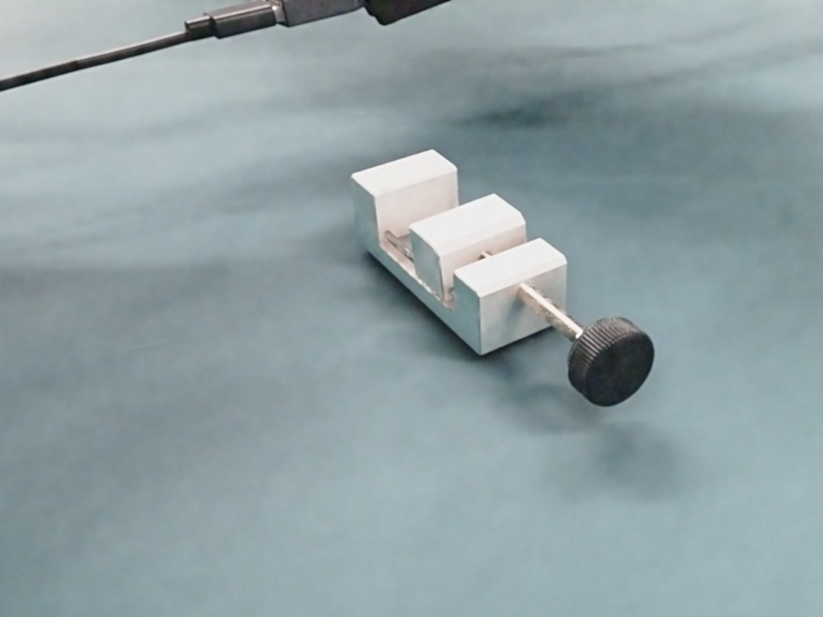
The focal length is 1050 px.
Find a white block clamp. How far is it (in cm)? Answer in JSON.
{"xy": [434, 237], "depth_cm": 25.0}
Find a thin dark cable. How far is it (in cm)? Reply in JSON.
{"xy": [26, 77], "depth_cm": 29.5}
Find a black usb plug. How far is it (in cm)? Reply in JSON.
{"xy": [226, 22], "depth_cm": 31.1}
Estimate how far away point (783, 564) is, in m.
0.198
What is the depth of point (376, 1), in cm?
33.1
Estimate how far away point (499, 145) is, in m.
0.343
